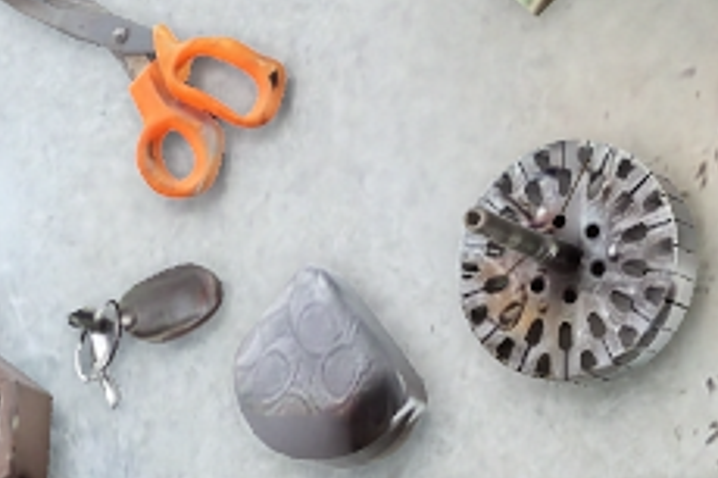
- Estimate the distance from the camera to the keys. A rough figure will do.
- 2.2 m
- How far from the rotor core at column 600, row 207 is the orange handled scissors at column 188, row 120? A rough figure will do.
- 0.3 m
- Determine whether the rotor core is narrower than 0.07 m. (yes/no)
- no
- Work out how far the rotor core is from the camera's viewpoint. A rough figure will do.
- 2.0 m
